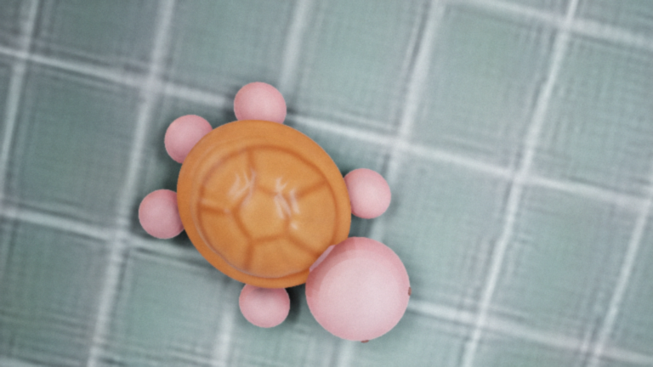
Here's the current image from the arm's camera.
<question>In this image, is the spot at pixel (371, 94) over 40 centimetres away from the camera?</question>
<answer>No</answer>
<question>In this image, is the spot at pixel (222, 45) over 10 centimetres away from the camera?</question>
<answer>Yes</answer>
<question>In this image, is the spot at pixel (9, 128) over 55 centimetres away from the camera?</question>
<answer>No</answer>
<question>In this image, is the orange turtle toy at (224, 204) over 40 centimetres away from the camera?</question>
<answer>No</answer>
